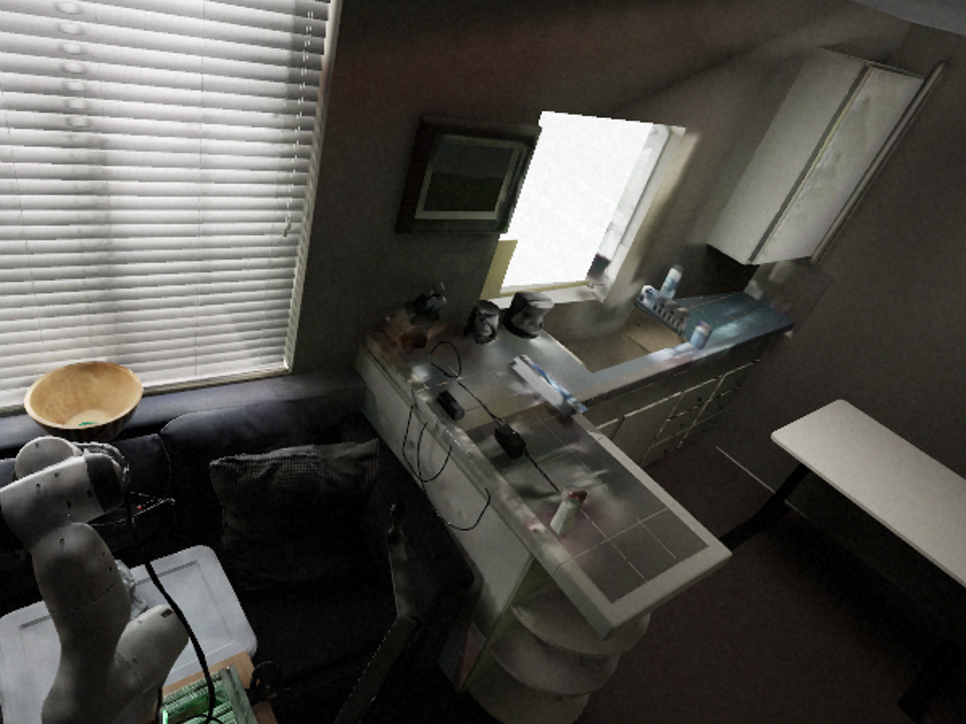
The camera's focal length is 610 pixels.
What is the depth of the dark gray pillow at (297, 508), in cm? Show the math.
Actual span ≈ 46.5 cm
Edge pixels: (292, 443), (305, 589)
Span in the image = √((305 − 292)² + (589 − 443)²) = 147 px
Depth = focal length × actual span / span in the image = 610 × 46.5 / 147 = 193.0 cm
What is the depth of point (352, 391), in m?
2.356
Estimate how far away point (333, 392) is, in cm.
231.0
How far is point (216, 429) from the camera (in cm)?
200.7
